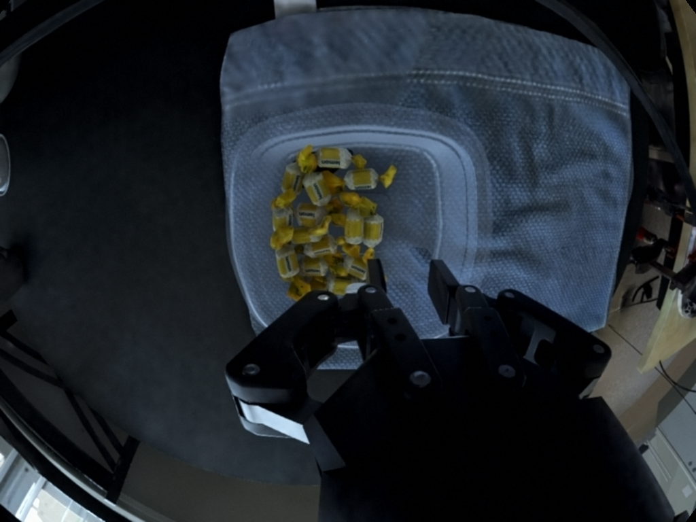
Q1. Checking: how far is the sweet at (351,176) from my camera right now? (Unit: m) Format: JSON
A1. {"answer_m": 0.207}

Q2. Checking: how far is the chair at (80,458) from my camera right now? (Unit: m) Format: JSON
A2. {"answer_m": 0.337}

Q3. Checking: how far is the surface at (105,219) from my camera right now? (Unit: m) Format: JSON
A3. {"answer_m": 0.240}

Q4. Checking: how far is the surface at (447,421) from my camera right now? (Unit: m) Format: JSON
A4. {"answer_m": 0.062}

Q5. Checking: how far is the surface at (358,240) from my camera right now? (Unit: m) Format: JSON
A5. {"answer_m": 0.222}

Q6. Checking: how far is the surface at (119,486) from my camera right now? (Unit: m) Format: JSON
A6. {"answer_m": 0.344}

